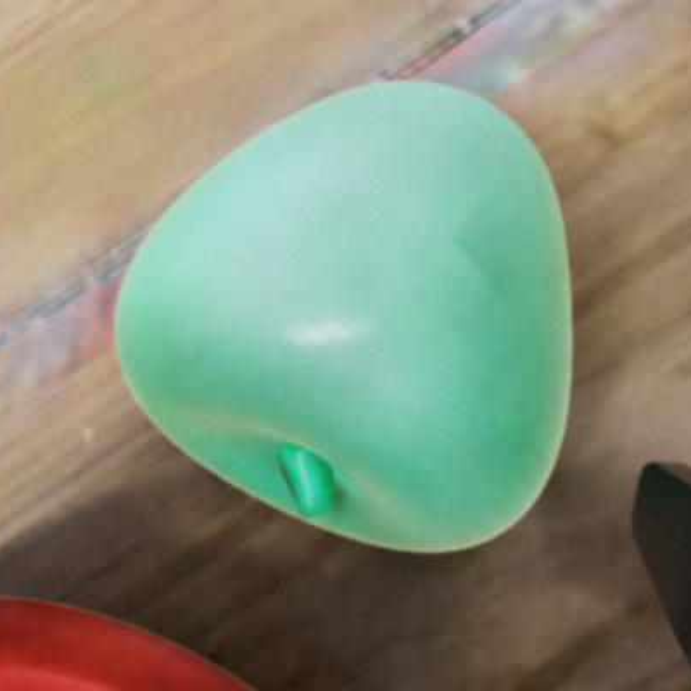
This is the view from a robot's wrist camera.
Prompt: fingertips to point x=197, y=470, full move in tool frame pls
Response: 1.7 cm left; 2.7 cm down; 5.6 cm forward

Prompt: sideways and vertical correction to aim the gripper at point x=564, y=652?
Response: 4.6 cm right; 4.2 cm down

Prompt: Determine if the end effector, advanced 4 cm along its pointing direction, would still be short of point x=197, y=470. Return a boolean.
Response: true

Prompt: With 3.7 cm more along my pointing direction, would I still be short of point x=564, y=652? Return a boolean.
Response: false

